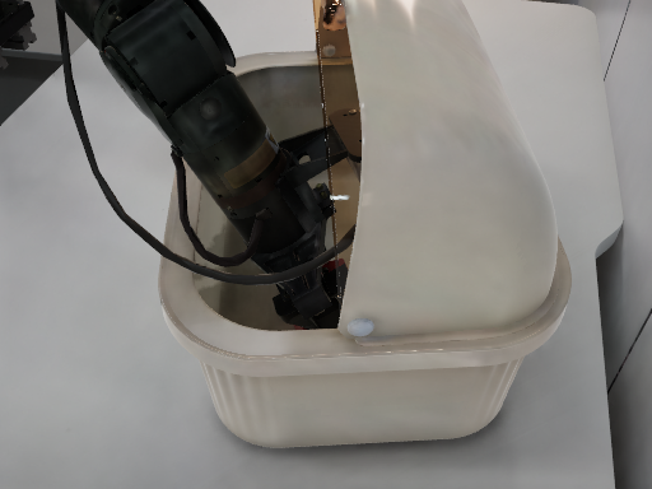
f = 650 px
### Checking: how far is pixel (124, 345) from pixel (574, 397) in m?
Approx. 0.362 m

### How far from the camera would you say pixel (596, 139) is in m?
Approx. 0.738 m

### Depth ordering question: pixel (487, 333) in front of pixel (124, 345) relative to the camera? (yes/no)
Yes

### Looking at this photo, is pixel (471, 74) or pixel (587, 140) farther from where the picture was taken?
Pixel (587, 140)

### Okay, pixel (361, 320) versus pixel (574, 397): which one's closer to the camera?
Pixel (361, 320)

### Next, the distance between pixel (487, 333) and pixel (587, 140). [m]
Approx. 0.447 m

